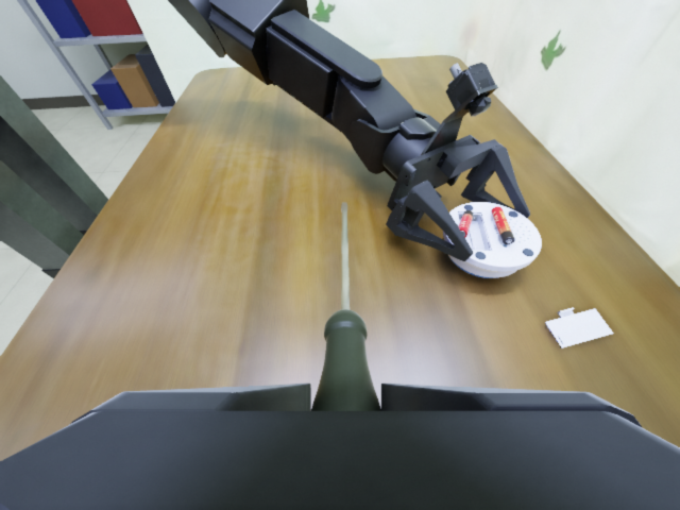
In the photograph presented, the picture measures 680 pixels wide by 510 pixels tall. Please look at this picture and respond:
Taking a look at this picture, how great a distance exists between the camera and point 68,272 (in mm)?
312

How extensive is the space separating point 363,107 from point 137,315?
0.319 metres

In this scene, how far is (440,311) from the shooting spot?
0.268m

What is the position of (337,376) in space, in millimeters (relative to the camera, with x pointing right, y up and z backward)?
(-1, -47, -107)

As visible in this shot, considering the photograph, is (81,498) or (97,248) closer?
(81,498)

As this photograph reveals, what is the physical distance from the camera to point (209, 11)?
1.176 ft

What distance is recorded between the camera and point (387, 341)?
0.252 m

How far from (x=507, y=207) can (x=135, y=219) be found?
44.8cm

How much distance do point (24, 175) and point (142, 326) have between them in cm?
42.2

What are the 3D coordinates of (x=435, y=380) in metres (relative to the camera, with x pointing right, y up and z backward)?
(0.078, -0.104, -0.230)

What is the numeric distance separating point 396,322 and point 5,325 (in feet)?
5.279

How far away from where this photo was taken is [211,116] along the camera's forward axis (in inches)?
21.15

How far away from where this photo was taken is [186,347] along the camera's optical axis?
0.833ft

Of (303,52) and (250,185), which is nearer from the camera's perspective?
(303,52)

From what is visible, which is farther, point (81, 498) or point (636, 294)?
point (636, 294)

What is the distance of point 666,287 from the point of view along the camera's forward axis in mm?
277

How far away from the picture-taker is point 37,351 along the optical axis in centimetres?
25.6
